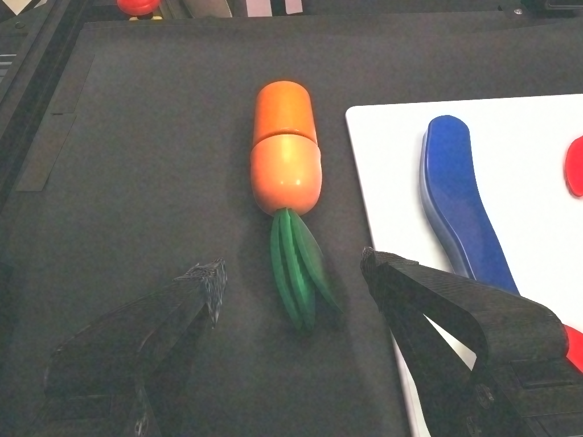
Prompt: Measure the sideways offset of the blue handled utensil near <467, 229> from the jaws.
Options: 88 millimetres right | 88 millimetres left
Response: 88 millimetres right

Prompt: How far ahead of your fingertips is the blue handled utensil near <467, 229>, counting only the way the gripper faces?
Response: 9 millimetres

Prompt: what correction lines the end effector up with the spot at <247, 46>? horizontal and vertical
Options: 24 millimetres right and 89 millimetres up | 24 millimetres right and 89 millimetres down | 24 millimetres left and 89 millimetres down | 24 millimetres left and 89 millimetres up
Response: 24 millimetres left and 89 millimetres up

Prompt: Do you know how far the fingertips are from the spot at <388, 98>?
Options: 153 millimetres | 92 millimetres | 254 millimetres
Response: 153 millimetres

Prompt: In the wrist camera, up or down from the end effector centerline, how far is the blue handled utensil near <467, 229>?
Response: 7 millimetres up

